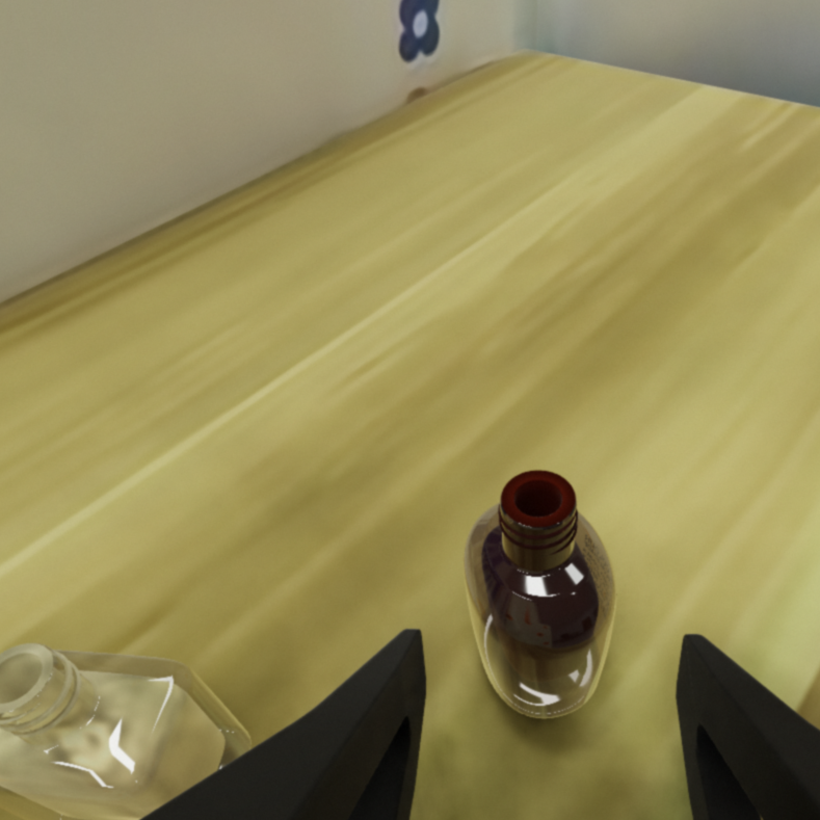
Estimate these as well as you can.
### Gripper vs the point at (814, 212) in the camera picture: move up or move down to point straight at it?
up

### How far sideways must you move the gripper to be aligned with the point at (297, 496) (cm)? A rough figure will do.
7 centimetres left

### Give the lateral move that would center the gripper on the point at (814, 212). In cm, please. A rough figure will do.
10 centimetres right

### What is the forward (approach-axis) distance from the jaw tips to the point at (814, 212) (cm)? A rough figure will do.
20 centimetres

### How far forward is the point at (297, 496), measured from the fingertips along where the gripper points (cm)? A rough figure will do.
6 centimetres

